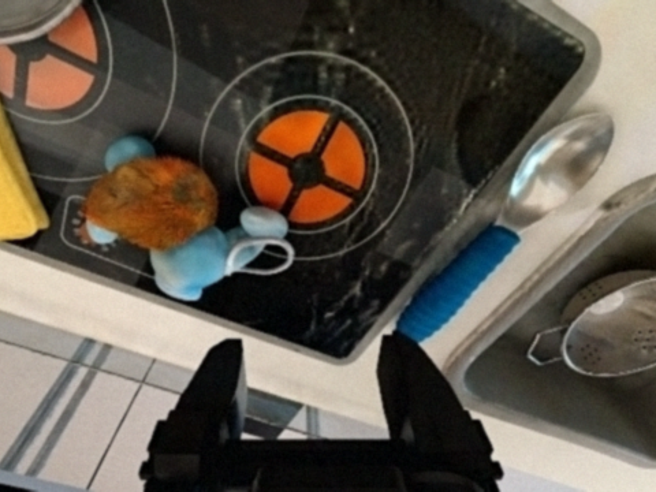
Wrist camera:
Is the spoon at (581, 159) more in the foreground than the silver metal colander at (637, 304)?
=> Yes
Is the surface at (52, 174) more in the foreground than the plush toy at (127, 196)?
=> No
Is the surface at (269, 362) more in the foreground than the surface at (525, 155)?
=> No
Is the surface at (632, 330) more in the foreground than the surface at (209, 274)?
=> No
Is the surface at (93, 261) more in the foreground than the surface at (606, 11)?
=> No
